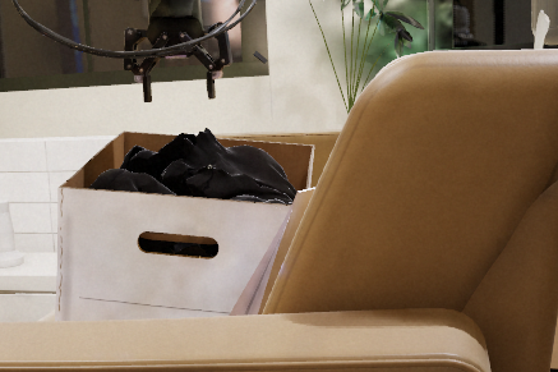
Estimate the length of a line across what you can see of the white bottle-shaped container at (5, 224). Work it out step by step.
Real span ≈ 21.5 cm
Endpoints: (5, 199), (5, 268)
Apparent span = 268 - 199 = 69 px
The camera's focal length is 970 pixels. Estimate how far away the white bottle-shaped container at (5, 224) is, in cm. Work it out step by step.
Distance = focal length · real span / apparent span = 970 · 21.5 / 69 = 302.2 cm
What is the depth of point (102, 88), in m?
3.299
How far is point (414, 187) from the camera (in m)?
0.571
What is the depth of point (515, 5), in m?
2.910
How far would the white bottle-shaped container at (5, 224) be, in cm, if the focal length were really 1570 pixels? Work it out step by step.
Distance = focal length · real span / apparent span = 1570 · 21.5 / 69 = 489.2 cm
